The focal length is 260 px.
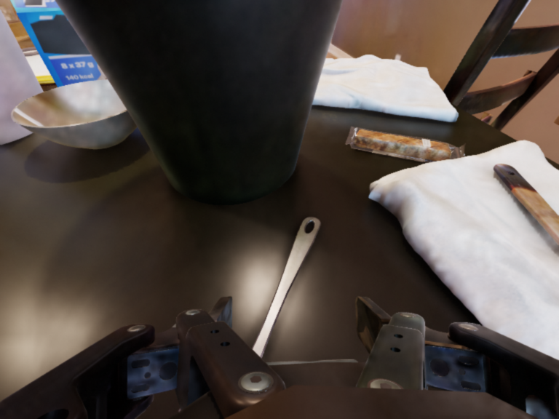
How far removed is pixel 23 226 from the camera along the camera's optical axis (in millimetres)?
268

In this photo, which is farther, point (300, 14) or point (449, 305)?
point (449, 305)

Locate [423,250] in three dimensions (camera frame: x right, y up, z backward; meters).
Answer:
(0.127, -0.036, -0.226)

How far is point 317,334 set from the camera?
19.1cm

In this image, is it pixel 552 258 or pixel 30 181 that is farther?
pixel 30 181

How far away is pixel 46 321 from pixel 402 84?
1.923ft

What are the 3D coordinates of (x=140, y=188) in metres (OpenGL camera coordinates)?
(-0.170, 0.025, -0.312)

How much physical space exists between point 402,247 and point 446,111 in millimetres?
306

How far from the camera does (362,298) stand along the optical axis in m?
0.136

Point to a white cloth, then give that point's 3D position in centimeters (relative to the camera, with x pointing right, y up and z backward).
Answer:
(339, 76), at (12.5, 27.8, -53.4)

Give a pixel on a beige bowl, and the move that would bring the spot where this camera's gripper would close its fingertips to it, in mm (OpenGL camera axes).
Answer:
(95, 118), offset (-305, 207, -264)

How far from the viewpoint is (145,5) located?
0.143 meters

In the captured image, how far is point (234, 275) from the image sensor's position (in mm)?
226

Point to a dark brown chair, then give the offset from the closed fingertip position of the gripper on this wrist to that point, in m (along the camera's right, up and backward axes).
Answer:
(496, 30), offset (0.384, 0.383, -0.313)

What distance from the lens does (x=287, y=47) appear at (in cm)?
17.9

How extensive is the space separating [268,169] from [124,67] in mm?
144

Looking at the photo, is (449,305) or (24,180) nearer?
(449,305)

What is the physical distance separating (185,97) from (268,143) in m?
0.082

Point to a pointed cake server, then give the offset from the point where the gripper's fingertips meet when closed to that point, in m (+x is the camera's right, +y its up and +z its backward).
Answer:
(269,321), offset (-0.015, -0.025, -0.042)

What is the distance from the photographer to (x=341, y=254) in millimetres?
241

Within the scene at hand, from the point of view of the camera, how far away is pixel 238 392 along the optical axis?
0.157 feet

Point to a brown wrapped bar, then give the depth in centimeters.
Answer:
[423, 148], 33.8 centimeters
